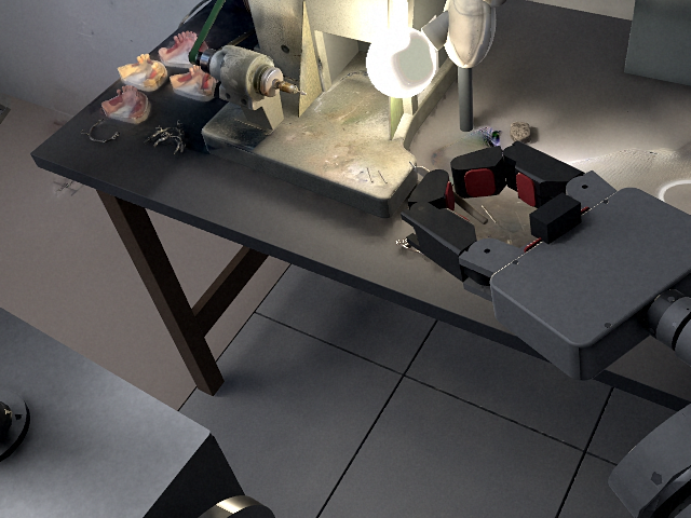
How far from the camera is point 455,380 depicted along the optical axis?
5.644 feet

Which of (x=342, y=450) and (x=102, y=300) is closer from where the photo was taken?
(x=342, y=450)

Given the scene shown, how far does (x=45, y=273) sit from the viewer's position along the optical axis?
2.080 metres

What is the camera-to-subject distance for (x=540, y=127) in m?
1.156

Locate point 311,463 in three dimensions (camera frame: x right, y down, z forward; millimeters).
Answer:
(-69, 414, 1639)

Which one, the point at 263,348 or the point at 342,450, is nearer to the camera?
the point at 342,450

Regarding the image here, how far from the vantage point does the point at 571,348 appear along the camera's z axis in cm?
63.1

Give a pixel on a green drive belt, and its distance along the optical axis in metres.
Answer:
(218, 5), 1.149 metres

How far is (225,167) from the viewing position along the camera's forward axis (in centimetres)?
118.9

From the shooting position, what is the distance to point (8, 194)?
90.56 inches

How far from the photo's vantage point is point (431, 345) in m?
1.785

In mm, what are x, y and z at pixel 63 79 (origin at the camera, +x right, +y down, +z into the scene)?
(-824, -524, 2365)

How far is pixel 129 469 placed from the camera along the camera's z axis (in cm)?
59.5

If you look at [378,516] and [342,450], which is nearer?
[378,516]

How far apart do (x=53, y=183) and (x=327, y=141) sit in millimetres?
1424

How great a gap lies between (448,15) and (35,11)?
1581 millimetres

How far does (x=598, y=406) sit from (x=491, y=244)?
3.373ft

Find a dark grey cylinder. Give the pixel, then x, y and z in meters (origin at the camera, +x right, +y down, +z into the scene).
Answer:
(464, 97), at (0.165, -0.224, 1.124)

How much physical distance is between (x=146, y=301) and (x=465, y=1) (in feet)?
4.148
